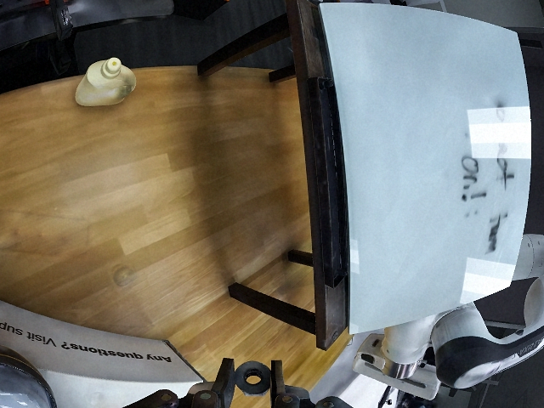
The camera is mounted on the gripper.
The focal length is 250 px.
Question: In the photo, does the whiteboard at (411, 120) appear to the left of the hand?
Answer: No.

Question: Please report the left/right offset of the cream colored bottle at (108, 91) from the gripper. [inches] A rough figure will do. Leave out the unit. Count right as positive.
Answer: -6

Question: With 7 in more along my pointing direction, would I still be short of the whiteboard?
Answer: No.

Question: If the gripper moves 0.95 in in the direction it points, is it still short of the cream colored bottle at (108, 91), or not?
Answer: Yes.

Question: Estimate the vertical offset, in the gripper's own frame, from the end-effector axis to the cream colored bottle at (108, 91). [inches] A rough figure will do. Leave out the unit. Positive means down.
Answer: -9

